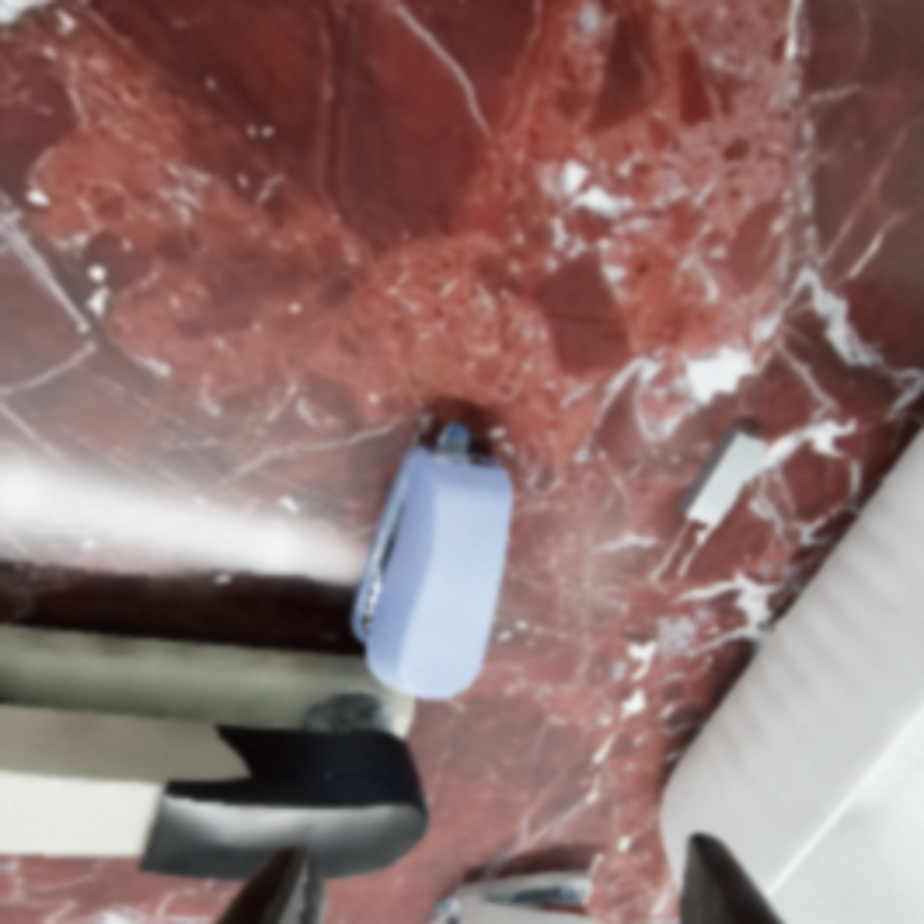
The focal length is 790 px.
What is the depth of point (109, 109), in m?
0.14
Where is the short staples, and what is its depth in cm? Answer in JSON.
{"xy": [726, 475], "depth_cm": 23.2}
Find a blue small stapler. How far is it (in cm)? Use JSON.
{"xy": [458, 559], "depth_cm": 18.0}
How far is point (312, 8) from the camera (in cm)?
14.4
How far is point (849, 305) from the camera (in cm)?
22.5
